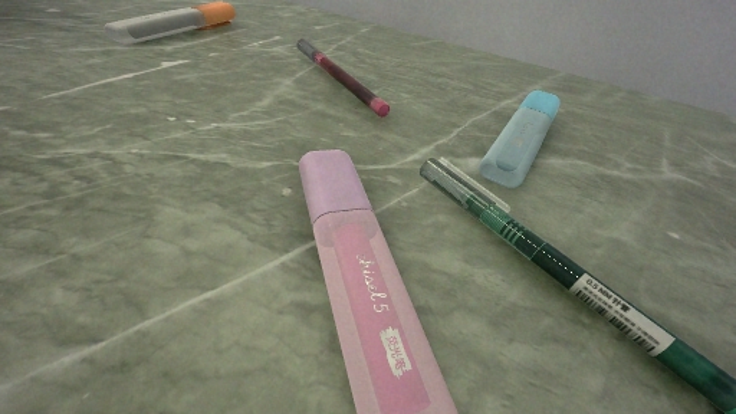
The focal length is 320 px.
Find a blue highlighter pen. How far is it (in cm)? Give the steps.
Location: (519, 141)
Endpoints: (497, 136), (535, 155)
Apparent size = sqrt((535 - 497)**2 + (155 - 136)**2) = 42 px
Physical size ~ 2.3 cm
Depth = focal length * physical size / apparent size = 320 * 2.3 / 42 = 17.5 cm
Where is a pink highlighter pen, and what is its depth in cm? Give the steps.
Location: (380, 338)
Endpoints: (337, 336), (412, 305)
Apparent size = sqrt((412 - 337)**2 + (336 - 305)**2) = 81 px
Physical size ~ 2.3 cm
Depth = focal length * physical size / apparent size = 320 * 2.3 / 81 = 9.1 cm
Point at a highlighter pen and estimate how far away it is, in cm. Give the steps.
Location: (140, 29)
Endpoints: (108, 35), (203, 16)
Apparent size = sqrt((203 - 108)**2 + (35 - 16)**2) = 97 px
Physical size ~ 8.1 cm
Depth = focal length * physical size / apparent size = 320 * 8.1 / 97 = 26.7 cm
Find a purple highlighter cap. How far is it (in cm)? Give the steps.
Location: (321, 186)
Endpoints: (303, 191), (359, 177)
Apparent size = sqrt((359 - 303)**2 + (191 - 177)**2) = 58 px
Physical size ~ 2.3 cm
Depth = focal length * physical size / apparent size = 320 * 2.3 / 58 = 12.7 cm
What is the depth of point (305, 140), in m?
0.19
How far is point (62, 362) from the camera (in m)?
0.09
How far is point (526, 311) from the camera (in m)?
0.12
